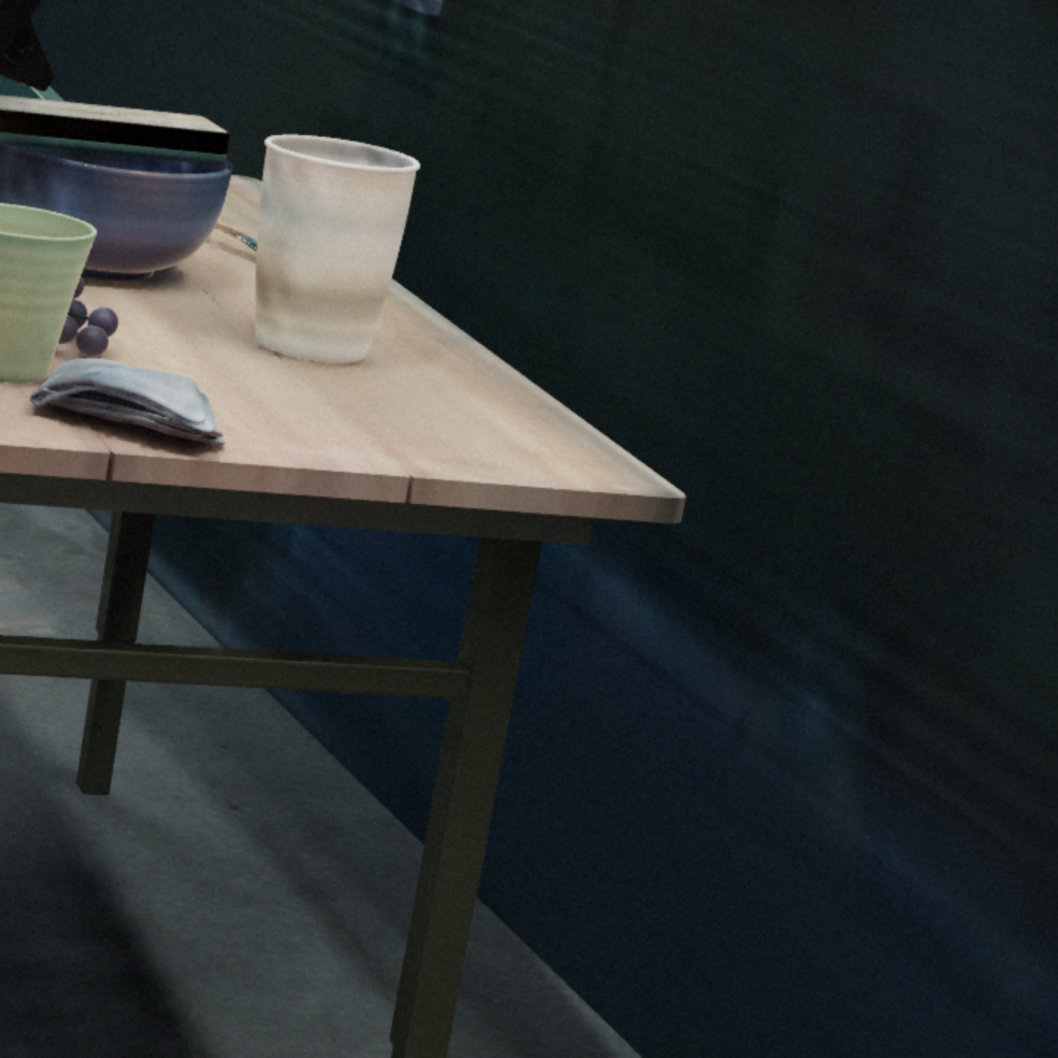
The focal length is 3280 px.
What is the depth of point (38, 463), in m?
1.515
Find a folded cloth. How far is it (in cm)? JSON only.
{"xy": [162, 397], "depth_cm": 153.9}
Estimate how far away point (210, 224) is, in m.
1.908
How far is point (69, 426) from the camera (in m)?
1.560
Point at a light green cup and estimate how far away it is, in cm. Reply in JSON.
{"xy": [8, 309], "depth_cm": 160.3}
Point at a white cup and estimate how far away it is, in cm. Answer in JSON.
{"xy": [307, 282], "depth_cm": 176.0}
